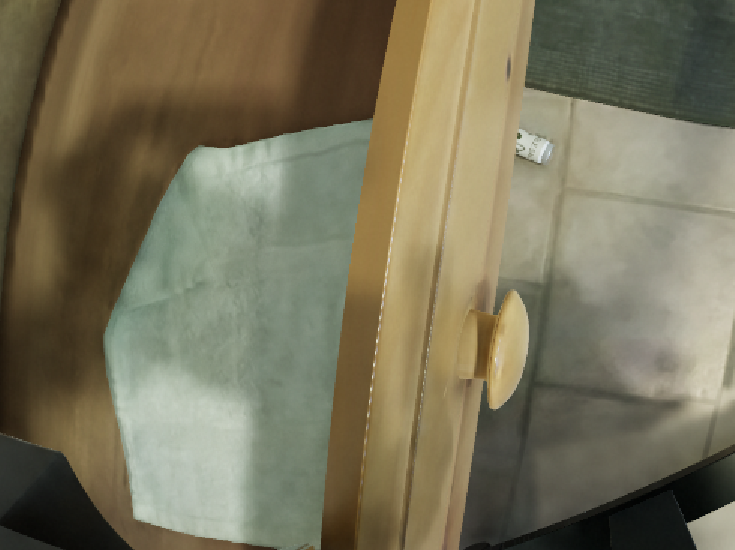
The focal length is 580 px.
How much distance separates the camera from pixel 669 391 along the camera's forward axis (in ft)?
2.557

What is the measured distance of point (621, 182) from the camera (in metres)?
0.817

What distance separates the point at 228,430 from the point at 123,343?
9.5 centimetres

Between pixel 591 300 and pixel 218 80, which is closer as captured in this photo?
pixel 218 80

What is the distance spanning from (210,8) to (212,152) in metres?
0.103

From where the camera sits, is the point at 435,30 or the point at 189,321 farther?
the point at 189,321

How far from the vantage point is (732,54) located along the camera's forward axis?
74.3 centimetres

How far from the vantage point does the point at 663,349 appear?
786 mm

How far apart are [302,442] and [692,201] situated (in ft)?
2.415

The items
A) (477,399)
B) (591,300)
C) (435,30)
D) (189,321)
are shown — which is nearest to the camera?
(435,30)

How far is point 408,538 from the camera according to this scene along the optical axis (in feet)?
0.569

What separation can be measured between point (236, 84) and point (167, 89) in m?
0.058

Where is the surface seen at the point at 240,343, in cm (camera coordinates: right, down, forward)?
(-7.2, 3.9, 32.0)

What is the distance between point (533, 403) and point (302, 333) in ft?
2.128

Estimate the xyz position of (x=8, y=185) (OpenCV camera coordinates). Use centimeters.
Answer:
(-30.0, -6.8, 41.2)

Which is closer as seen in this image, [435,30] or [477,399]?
[435,30]

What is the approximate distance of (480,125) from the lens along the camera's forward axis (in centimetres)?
18.8

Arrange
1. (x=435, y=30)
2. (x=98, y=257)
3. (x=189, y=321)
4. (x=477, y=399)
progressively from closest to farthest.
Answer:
(x=435, y=30) < (x=477, y=399) < (x=189, y=321) < (x=98, y=257)

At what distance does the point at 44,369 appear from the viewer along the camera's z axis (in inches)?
15.57

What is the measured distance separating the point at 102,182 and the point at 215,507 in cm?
22.5

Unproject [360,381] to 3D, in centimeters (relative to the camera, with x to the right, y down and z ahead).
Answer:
(-0.2, 2.8, 14.9)

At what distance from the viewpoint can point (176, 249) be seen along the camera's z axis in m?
0.339

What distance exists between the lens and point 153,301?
345 millimetres
